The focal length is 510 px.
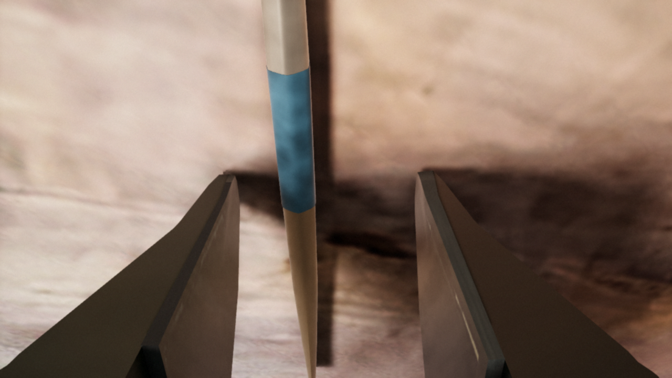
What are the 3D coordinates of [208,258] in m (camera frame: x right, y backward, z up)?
(-0.027, -0.110, -0.015)

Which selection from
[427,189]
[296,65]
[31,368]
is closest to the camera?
[31,368]

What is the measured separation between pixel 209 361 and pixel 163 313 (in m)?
0.027

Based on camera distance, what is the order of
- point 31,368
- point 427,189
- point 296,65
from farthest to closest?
point 427,189, point 296,65, point 31,368

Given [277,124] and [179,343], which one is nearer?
[179,343]

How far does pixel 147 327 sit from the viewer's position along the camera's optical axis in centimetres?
8.7

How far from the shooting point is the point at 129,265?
0.102 metres

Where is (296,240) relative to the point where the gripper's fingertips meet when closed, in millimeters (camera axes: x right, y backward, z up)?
(-9, 0, -8)

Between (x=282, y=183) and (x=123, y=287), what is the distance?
4.7 centimetres

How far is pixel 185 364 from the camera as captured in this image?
0.095 m

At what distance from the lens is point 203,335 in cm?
10.7

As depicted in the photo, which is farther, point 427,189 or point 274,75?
point 427,189

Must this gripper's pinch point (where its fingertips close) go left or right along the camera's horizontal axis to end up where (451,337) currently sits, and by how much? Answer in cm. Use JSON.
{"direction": "right", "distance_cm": 2.5}

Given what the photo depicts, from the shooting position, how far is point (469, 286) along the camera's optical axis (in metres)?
0.095

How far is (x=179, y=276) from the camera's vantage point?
98mm

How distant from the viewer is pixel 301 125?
0.116 m

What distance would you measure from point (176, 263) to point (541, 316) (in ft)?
0.227

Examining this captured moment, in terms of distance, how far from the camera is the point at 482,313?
8.9 centimetres

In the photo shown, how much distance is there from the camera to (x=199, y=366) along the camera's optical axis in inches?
4.09

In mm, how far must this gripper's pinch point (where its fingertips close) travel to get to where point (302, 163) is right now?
25

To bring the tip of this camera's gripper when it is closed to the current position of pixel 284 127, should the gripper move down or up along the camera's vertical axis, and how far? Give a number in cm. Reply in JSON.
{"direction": "up", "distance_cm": 2.1}

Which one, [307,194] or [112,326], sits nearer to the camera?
[112,326]

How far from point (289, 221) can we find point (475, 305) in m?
0.063

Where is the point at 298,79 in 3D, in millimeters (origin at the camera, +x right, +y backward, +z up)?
(-8, -108, 23)

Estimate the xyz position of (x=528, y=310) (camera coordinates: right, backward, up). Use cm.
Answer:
(3.4, -9.0, -2.1)
